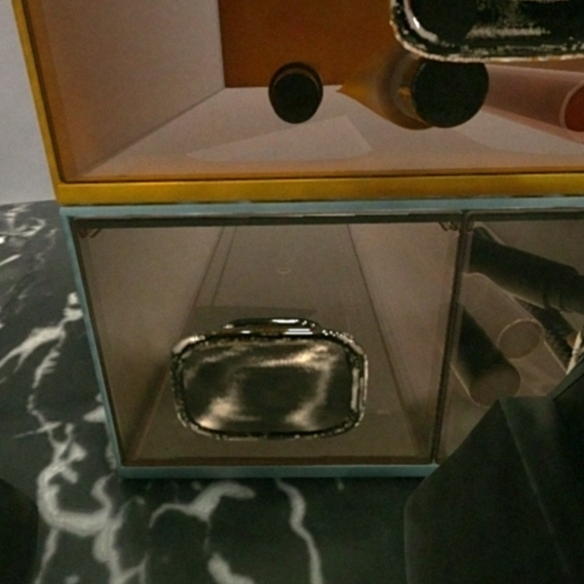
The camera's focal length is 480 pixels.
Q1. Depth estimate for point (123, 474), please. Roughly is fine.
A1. 0.13m

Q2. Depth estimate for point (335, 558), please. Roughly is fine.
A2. 0.11m

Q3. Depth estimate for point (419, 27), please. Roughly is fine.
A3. 0.07m

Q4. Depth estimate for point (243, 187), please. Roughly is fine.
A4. 0.09m

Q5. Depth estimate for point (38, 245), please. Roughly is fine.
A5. 0.28m

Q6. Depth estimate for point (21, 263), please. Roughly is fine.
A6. 0.25m

